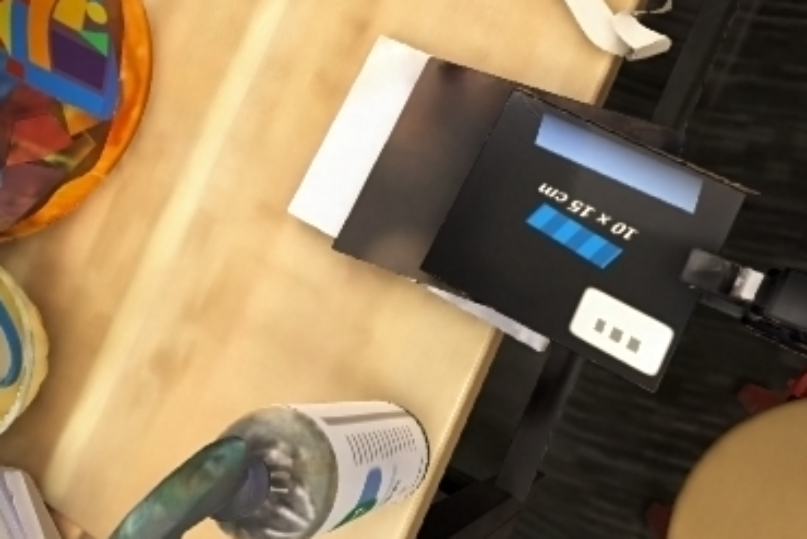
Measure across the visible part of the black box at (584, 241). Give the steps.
Real size ≈ 13.3 cm
Endpoints: (536, 333), (637, 142)
Apparent size = sqrt((637 - 536)^2 + (333 - 142)^2) = 216 px
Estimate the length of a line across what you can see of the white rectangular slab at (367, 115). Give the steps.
Real size ≈ 15.0 cm
Endpoints: (311, 224), (405, 43)
Apparent size = sqrt((405 - 311)^2 + (224 - 43)^2) = 204 px
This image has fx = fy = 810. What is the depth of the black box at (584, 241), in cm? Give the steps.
Depth = focal length * real size / apparent size = 810 * 13.3 / 216 = 49.9 cm
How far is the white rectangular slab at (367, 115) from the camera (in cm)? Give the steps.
Depth = focal length * real size / apparent size = 810 * 15.0 / 204 = 59.6 cm
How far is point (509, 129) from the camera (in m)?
0.523
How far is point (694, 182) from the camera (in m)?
0.484
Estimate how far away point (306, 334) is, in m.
0.605
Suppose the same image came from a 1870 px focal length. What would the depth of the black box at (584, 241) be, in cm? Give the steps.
Depth = focal length * real size / apparent size = 1870 * 13.3 / 216 = 115.1 cm
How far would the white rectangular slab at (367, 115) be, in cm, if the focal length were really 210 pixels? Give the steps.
Depth = focal length * real size / apparent size = 210 * 15.0 / 204 = 15.4 cm
